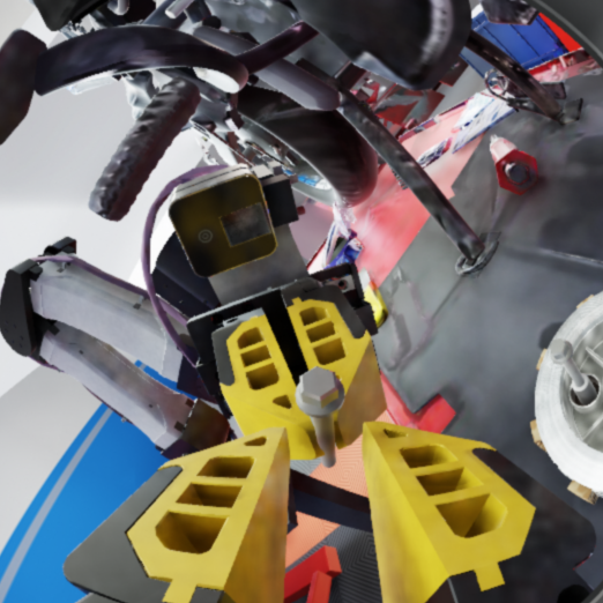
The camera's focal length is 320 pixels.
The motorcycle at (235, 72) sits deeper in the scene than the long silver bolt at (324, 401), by 3.3 centimeters.
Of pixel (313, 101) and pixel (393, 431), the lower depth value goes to pixel (393, 431).
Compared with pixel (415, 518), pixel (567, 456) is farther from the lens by 5.5 centimeters.
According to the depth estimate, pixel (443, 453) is 6.2 centimeters from the camera.
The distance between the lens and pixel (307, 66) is 26.2 centimeters.
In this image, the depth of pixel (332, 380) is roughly 6.6 centimeters.
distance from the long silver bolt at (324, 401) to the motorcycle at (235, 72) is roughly 11.8 centimeters
